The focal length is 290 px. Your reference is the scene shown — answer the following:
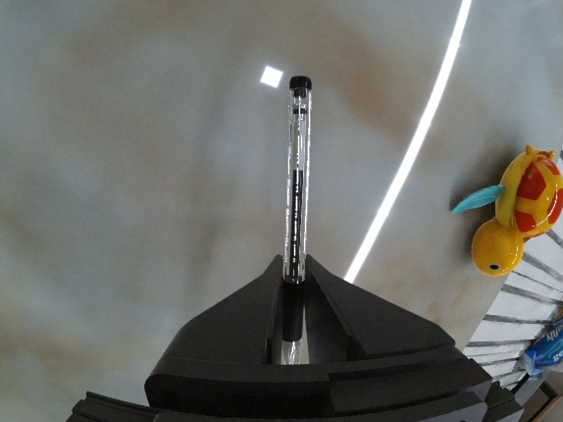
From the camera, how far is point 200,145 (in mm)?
143

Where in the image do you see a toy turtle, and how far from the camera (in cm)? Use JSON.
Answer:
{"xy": [522, 200], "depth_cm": 15.3}

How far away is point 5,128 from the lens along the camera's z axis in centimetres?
11.3

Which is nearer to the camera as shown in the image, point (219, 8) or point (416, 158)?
point (219, 8)

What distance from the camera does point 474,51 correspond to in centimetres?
14.7

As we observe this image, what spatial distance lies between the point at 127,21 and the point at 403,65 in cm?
15.7

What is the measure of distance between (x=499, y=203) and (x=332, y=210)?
0.436ft

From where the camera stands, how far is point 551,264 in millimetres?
256

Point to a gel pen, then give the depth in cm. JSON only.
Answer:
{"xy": [288, 355], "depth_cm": 12.2}

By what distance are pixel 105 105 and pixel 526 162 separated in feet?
0.89

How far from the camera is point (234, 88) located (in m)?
0.14

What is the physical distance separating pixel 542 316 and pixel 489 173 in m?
0.35

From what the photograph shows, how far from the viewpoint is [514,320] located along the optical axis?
0.960ft

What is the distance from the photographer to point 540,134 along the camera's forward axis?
0.18 metres

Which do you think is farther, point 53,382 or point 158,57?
point 53,382

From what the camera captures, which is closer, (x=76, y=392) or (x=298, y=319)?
(x=298, y=319)

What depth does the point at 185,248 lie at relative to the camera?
16.1cm

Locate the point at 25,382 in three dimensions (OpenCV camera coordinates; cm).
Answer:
(-21.1, 14.2, 13.8)

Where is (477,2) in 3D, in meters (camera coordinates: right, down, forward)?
(0.143, -0.151, 0.134)
